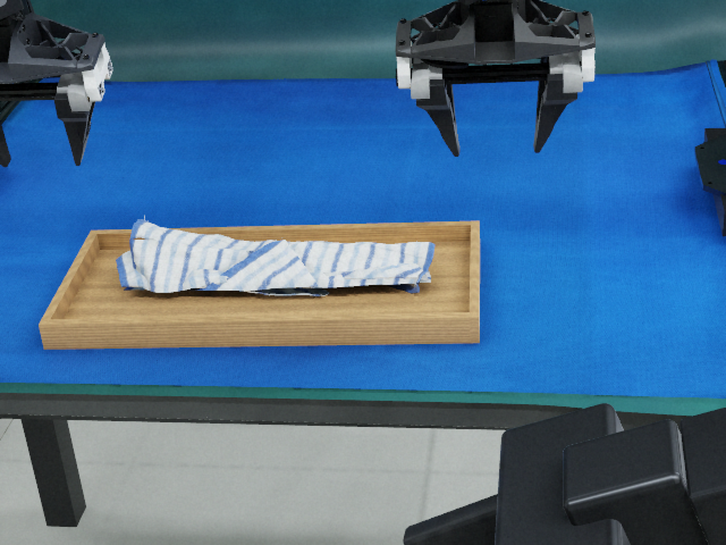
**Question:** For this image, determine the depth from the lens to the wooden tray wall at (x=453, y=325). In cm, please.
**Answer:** ~106.2 cm

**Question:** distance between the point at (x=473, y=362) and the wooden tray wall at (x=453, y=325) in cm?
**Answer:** ~3.7 cm

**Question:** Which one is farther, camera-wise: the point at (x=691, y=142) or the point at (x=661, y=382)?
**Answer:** the point at (x=691, y=142)

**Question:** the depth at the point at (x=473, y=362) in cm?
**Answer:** ~104.6 cm

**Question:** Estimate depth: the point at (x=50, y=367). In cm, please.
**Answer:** ~108.3 cm

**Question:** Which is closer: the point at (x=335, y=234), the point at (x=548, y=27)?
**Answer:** the point at (x=548, y=27)

